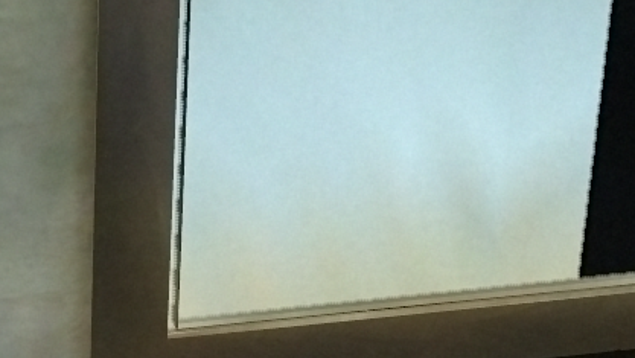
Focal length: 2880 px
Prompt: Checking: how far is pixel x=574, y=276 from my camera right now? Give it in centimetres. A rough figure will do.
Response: 200 cm

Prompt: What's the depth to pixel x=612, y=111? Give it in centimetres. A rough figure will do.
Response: 194 cm

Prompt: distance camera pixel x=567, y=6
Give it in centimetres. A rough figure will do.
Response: 189 cm

